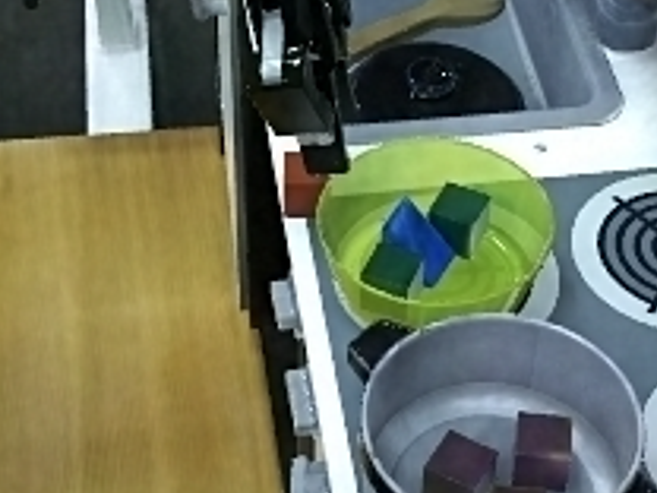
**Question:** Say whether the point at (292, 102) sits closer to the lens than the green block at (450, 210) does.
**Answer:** Yes.

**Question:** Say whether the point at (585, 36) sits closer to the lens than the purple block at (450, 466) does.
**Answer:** No.

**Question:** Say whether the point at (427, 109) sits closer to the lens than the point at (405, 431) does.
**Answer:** No.

